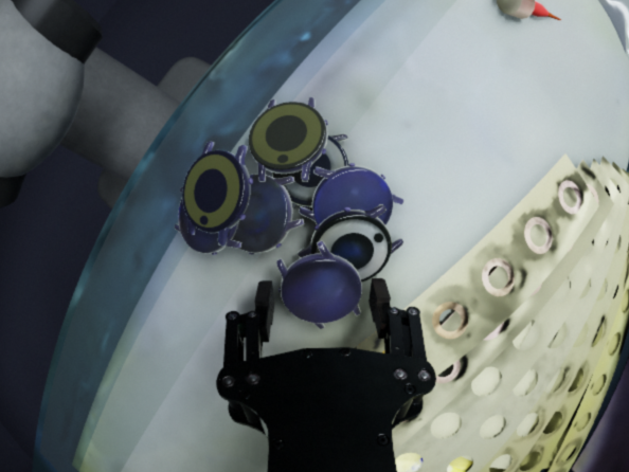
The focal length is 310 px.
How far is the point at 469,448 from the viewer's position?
183mm

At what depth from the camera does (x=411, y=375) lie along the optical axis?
4.40 inches

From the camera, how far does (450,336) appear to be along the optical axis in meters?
0.184

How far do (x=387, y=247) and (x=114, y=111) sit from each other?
1.401 feet

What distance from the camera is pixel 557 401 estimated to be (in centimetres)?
17.8

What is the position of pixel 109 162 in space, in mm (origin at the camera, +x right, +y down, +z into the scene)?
(-329, -119, 406)

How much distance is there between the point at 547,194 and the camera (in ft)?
0.583

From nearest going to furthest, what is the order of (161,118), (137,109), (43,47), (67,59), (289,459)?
(289,459) → (43,47) → (67,59) → (137,109) → (161,118)

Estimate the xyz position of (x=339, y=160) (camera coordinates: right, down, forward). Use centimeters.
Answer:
(1.5, -4.7, 18.4)

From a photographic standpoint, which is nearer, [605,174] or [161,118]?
[605,174]

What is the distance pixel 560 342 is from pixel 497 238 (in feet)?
0.365

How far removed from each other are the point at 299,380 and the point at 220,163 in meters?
0.120

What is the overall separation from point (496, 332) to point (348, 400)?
0.138 m

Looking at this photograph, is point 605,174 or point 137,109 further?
point 137,109

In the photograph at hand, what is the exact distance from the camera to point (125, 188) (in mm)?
205

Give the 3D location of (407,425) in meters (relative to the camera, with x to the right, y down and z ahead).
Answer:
(0.067, 0.138, 0.185)

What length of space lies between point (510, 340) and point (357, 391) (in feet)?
0.471

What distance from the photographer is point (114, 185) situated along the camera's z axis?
690 mm

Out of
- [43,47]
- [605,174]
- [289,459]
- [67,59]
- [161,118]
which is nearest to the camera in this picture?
[289,459]

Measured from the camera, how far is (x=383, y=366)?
11.7 centimetres

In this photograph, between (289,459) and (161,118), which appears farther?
(161,118)

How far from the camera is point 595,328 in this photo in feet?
0.576

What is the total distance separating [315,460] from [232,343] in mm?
67
